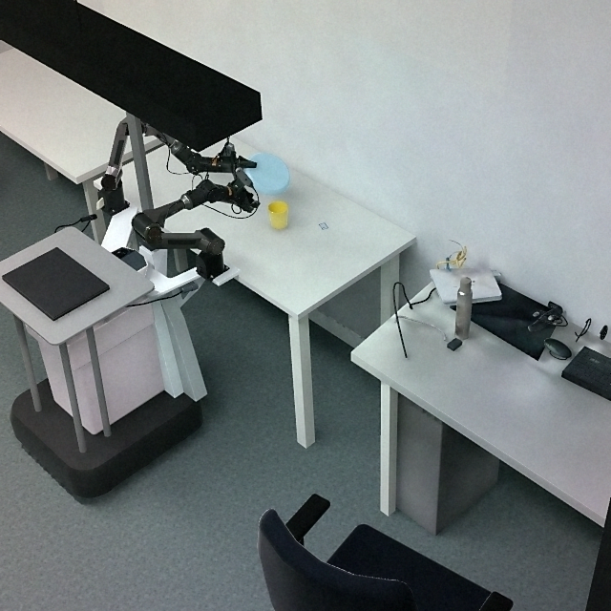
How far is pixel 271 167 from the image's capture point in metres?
3.903

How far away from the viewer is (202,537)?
12.427ft

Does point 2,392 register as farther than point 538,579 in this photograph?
Yes

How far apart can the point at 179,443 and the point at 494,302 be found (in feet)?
4.552

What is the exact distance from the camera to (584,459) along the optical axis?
300.9 cm

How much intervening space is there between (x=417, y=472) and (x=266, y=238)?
1.009 meters

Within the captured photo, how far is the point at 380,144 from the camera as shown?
12.327 ft

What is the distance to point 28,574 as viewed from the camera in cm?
370.0

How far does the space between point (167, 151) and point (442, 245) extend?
4.240ft

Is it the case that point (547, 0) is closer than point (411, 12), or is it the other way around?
point (547, 0)

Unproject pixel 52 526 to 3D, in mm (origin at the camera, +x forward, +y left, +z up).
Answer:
(3856, 925, -807)

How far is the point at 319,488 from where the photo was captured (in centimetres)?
393.9

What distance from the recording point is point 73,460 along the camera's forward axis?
384.0 centimetres

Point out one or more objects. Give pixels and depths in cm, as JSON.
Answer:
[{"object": "blue plate", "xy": [274, 178], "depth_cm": 388.5}, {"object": "laptop", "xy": [41, 286], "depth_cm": 358.6}, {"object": "yellow cup", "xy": [281, 221], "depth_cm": 389.0}, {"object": "metallic flask", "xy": [465, 286], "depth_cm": 327.5}, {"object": "keyboard", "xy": [579, 369], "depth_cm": 324.7}]

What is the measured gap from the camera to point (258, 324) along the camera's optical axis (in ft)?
15.300

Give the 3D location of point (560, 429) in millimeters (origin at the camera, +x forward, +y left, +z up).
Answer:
(3102, -750, -363)

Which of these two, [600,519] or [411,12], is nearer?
[600,519]

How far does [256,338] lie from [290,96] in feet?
3.648
